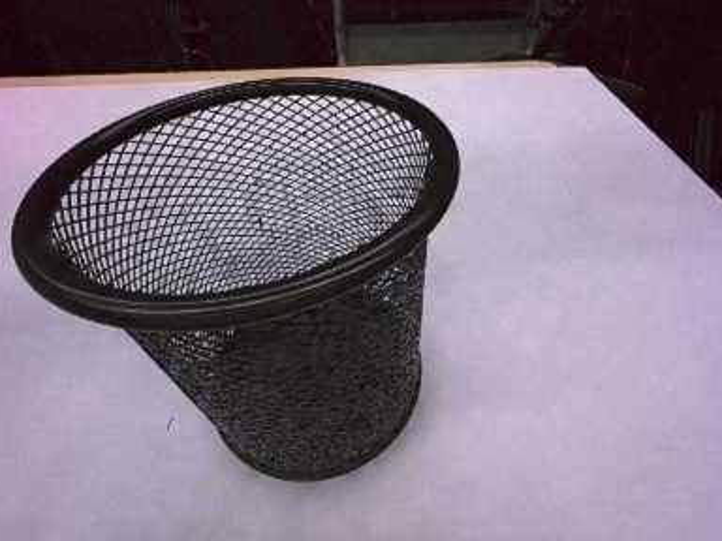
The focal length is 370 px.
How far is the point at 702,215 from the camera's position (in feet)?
0.657

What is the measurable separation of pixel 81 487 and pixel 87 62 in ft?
5.657

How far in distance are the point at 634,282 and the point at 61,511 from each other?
0.247 meters

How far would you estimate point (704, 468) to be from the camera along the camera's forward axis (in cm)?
11.5

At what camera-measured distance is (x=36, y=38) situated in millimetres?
1320

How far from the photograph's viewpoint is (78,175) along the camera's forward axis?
0.086 meters

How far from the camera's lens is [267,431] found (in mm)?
94

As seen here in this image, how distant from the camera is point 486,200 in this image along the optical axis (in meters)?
0.225

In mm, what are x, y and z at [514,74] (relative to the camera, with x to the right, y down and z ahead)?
(156, -197, 361)

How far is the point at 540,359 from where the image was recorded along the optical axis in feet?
0.485

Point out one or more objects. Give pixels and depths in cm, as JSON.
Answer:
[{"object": "black mesh cup", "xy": [348, 350], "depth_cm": 7.6}]

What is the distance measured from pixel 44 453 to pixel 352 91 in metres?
0.168

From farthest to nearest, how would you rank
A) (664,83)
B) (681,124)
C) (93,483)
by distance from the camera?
(664,83)
(681,124)
(93,483)

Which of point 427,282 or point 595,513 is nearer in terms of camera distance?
point 595,513

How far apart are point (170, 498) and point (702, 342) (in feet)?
0.695

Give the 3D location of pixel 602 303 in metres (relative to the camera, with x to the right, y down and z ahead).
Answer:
(0.112, 0.015, 0.164)

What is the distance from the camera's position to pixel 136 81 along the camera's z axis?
1.600ft

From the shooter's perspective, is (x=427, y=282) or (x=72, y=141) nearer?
(x=427, y=282)
